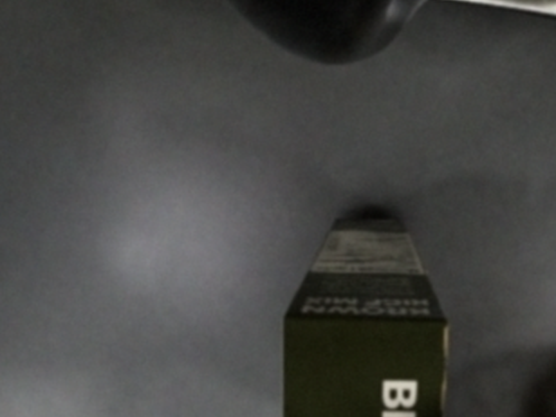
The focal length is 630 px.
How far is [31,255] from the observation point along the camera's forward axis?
1.020 ft

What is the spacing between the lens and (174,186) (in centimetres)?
29.8

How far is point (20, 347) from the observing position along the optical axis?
31.6 cm

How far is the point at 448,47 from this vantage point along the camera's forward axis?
275 mm

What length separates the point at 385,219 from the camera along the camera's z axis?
28.5cm

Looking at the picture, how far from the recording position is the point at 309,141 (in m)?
0.287

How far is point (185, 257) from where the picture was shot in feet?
0.986

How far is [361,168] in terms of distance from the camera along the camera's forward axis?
0.285 m

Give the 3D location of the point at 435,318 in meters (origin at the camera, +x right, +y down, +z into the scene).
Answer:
(0.029, 0.020, 0.112)

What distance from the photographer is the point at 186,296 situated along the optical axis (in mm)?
302

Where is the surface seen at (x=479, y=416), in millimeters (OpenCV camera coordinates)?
(98, 101, 286)
